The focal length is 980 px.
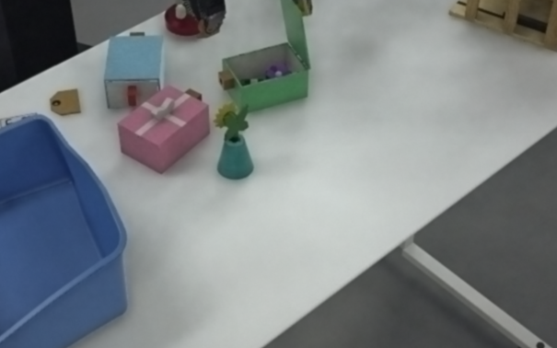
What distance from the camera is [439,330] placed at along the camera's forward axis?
2.116 m

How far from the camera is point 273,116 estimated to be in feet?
4.607

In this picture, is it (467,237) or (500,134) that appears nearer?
(500,134)

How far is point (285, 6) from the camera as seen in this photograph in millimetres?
1379

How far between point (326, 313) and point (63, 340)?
43.75 inches

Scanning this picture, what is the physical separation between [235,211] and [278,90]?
22.1cm

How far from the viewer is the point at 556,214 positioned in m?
2.367

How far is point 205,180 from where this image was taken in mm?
1308

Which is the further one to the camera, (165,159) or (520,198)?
(520,198)

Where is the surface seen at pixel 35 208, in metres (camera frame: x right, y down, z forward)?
(-0.314, 0.045, 1.258)

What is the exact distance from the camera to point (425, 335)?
210.5cm

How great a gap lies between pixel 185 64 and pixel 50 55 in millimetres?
646

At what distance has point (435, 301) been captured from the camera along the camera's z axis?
2171mm

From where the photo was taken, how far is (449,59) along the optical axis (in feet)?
4.934

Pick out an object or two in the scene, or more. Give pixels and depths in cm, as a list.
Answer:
- blue box (140,63): 140.3 cm
- vase (236,155): 128.9 cm
- green box (249,69): 144.9 cm
- pink box (139,153): 131.7 cm

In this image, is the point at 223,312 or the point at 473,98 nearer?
the point at 223,312

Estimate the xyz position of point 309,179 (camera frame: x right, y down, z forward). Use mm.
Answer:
(41, 7, 1312)

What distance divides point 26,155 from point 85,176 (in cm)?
13.1
